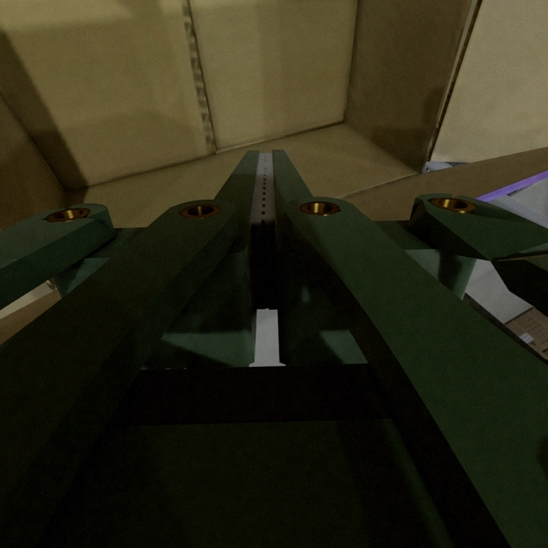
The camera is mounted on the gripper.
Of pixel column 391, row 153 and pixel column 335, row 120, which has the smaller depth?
Pixel column 391, row 153.
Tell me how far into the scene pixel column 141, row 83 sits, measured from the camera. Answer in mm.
288 millimetres.
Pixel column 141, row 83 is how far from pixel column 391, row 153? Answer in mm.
269 millimetres.
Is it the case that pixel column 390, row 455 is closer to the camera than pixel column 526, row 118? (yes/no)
Yes.
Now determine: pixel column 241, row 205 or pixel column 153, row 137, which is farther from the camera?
Pixel column 153, row 137.
